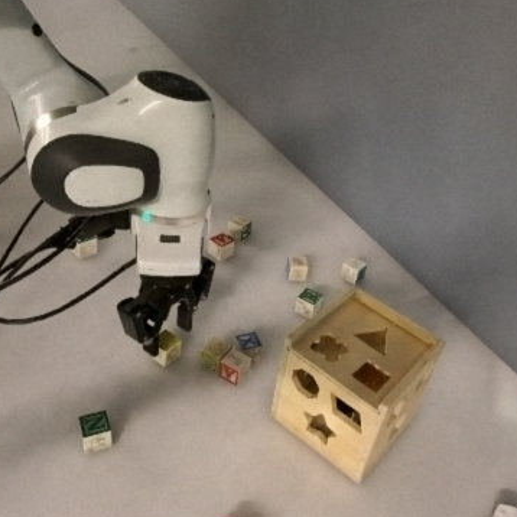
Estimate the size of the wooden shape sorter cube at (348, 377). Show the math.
True size: about 19.7 cm
Edge pixels: (301, 438), (399, 313)
Size in pixels = sqrt((399 - 301)^2 + (438 - 313)^2) = 159 px
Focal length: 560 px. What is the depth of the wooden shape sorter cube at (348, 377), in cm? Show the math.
Depth = focal length * true size / size in pixels = 560 * 19.7 / 159 = 69.4 cm
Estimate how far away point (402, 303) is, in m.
0.95
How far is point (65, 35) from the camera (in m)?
1.64
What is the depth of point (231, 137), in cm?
131.7
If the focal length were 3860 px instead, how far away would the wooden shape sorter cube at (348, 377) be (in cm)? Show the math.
Depth = focal length * true size / size in pixels = 3860 * 19.7 / 159 = 478.3 cm
